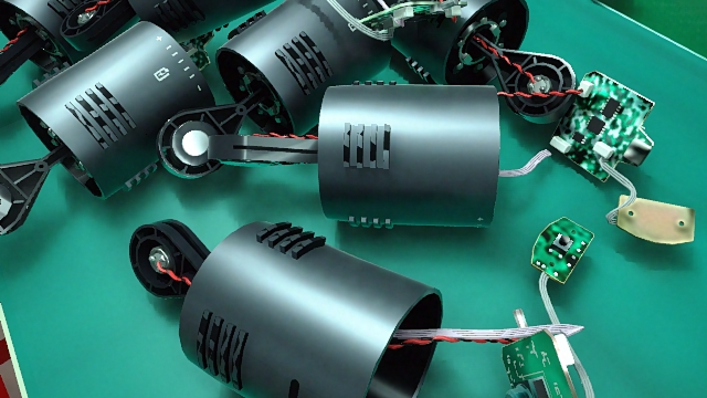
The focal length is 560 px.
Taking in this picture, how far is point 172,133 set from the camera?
9.38 inches

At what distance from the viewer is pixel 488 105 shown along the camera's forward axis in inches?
7.88

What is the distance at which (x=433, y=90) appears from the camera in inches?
8.29

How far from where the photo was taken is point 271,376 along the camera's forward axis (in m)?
0.155

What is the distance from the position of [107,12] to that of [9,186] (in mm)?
97

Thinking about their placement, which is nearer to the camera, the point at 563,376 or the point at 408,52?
the point at 563,376

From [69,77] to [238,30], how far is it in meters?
0.073

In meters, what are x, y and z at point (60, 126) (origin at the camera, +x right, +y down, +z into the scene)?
(-0.116, -0.029, 0.222)

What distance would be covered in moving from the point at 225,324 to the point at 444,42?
0.160 metres

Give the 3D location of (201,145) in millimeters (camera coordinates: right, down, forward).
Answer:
(-66, -23, 242)

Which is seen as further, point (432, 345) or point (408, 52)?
point (408, 52)

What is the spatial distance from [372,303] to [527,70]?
0.148 meters

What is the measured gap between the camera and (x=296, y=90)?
24.0 centimetres

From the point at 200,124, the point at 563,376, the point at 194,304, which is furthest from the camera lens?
the point at 200,124

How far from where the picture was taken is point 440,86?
214 mm

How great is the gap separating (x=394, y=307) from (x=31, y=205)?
0.173 m

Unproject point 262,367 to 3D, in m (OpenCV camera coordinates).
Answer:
(-0.025, 0.047, 0.156)

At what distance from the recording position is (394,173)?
20.1 cm

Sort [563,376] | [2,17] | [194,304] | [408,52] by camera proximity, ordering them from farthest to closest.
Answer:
[2,17] → [408,52] → [194,304] → [563,376]

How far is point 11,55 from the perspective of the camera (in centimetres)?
29.2

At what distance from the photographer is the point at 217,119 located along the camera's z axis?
0.251m

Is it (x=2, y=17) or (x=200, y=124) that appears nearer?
(x=200, y=124)

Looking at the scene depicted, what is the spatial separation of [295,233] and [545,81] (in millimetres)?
137
